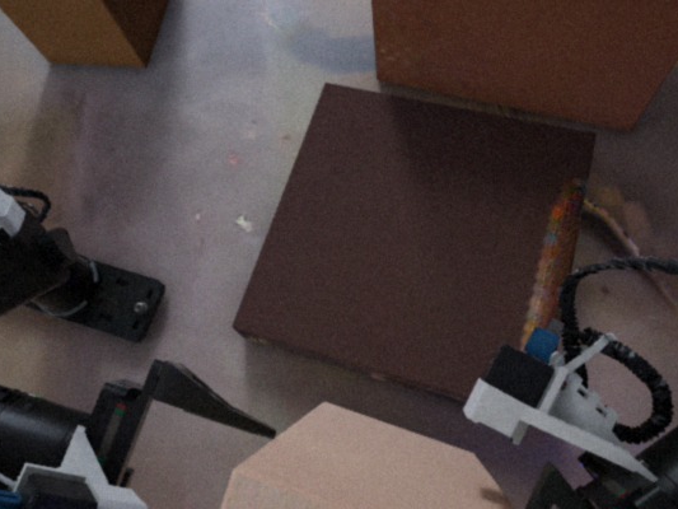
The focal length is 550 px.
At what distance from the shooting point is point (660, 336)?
53.4 cm

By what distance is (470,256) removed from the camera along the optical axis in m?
0.532

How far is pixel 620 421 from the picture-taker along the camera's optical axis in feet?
1.672

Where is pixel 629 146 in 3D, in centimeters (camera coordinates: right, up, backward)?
(31.5, 11.7, -60.9)

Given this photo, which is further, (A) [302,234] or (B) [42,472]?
(A) [302,234]

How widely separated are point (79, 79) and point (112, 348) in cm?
37.5

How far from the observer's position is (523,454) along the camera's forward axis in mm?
506

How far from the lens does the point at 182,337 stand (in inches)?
22.63

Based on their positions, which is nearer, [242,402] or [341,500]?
[341,500]

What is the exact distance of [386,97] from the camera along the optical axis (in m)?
0.607

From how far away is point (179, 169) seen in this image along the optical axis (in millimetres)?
651

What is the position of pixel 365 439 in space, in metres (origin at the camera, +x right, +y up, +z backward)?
(0.017, -0.121, -0.361)

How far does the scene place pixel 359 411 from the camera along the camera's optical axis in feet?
1.746

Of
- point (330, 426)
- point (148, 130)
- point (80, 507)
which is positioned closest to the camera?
point (80, 507)

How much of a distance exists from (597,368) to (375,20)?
0.412m

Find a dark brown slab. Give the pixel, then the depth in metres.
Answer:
(457, 237), 0.540 metres

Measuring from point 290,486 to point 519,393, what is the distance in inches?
5.60

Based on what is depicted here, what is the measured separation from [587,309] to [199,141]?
47.0 centimetres
